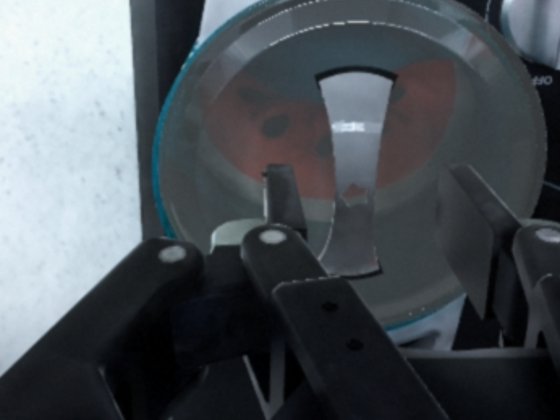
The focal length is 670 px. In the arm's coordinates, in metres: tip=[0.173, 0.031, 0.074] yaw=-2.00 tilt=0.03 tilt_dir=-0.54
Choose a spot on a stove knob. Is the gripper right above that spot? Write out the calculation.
Stove knob: at (543, 5)
Where the gripper would land: (355, 182)
Error right in the image ≈ 0.085 m
Error up in the image ≈ 0.035 m
Image right, in the arm's axes = (cos(yaw), sin(yaw)) = (cos(-2.00), sin(-2.00)) = (-0.416, -0.909)
Image up, in the arm's axes = (-sin(yaw), cos(yaw)) = (0.909, -0.416)
Move = error right * image right + error up * image up = 0.085 * (-0.416, -0.909) + 0.035 * (0.909, -0.416) = (-0.004, -0.092) m
Target = tip + move = (0.173, 0.031) + (-0.004, -0.092) = (0.169, -0.061) m
Distance to move = sqrt((-0.004)^2 + (-0.092)^2) = 0.092 m
Lined up (within 0.02 m)? 0.092 >= 0.02, so no
